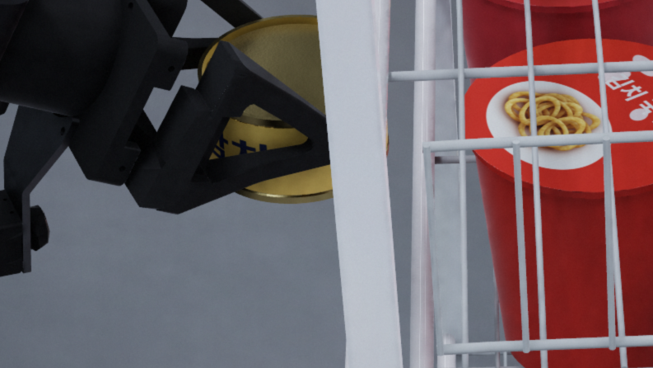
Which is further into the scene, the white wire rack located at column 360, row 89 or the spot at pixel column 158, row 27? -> the spot at pixel column 158, row 27
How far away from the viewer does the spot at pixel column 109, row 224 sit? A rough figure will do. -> roughly 2.0 m
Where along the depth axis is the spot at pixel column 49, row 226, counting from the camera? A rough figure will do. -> roughly 2.0 m
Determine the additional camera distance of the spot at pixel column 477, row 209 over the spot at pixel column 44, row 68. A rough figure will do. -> roughly 0.8 m
